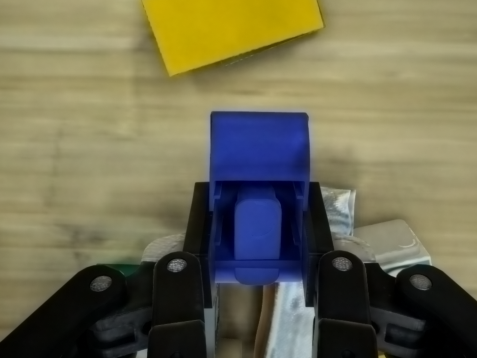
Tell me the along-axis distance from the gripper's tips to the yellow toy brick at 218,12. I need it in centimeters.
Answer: Approximately 4.3 centimeters
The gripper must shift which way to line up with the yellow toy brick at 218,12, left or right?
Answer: Left
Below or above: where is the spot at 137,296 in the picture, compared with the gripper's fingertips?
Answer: Below
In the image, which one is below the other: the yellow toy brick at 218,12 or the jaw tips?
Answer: The jaw tips
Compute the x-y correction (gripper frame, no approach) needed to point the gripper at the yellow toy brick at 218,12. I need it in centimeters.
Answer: 1.5 centimeters to the left / 5.8 centimeters up
